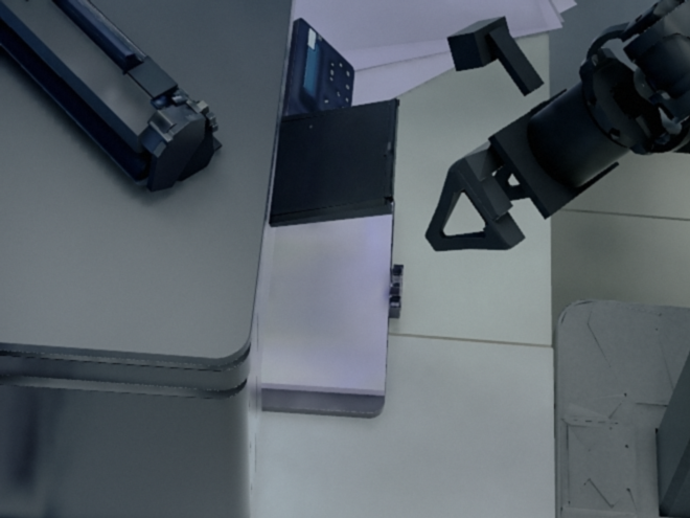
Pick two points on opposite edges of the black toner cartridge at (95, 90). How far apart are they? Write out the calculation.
True span ~ 7.1 cm
Opposite edges: (70, 116), (139, 48)
Span in pixels = sqrt((139 - 70)**2 + (116 - 48)**2) = 97 px
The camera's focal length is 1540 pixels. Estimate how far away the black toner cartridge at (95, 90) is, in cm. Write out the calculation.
Depth = focal length * true span / span in pixels = 1540 * 7.1 / 97 = 112.7 cm
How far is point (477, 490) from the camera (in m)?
1.276
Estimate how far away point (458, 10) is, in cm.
158.6
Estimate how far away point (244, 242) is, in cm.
109.3
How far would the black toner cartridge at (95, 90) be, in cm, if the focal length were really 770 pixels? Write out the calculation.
Depth = focal length * true span / span in pixels = 770 * 7.1 / 97 = 56.4 cm
